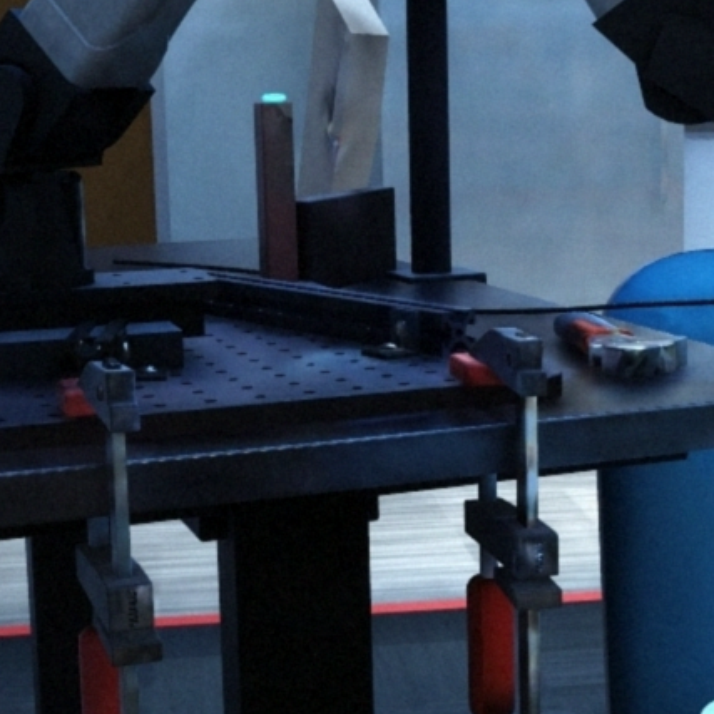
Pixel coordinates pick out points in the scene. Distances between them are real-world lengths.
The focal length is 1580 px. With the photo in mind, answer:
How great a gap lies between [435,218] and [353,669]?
1.800 feet

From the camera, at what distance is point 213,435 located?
2.483ft

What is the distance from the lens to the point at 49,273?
86.4 centimetres

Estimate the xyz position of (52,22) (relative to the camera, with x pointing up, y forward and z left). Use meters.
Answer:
(0.173, 0.815, 0.157)

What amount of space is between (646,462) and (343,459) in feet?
0.774

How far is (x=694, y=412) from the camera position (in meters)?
0.801

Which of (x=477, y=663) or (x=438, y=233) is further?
(x=438, y=233)

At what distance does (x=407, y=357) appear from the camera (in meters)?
0.878

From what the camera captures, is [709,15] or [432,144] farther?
[432,144]

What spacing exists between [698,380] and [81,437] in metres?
0.339

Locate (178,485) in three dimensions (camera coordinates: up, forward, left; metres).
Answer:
(-0.058, 0.719, 0.081)

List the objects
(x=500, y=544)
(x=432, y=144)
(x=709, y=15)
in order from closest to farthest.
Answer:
(x=709, y=15), (x=500, y=544), (x=432, y=144)

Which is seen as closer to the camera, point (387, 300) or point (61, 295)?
point (61, 295)

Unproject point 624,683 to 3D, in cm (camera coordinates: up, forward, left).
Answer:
(-25.1, 122.1, -20.6)

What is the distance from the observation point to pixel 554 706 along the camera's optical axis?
93.38 inches

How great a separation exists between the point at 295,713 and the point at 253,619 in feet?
0.191

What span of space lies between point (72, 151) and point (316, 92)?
0.524m

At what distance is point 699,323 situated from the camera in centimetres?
117.6

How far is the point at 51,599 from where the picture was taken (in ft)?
5.182

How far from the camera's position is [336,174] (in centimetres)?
134.8

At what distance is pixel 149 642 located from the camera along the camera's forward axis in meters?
0.690

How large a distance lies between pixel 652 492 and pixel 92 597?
1.879ft

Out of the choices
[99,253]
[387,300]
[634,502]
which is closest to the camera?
[387,300]
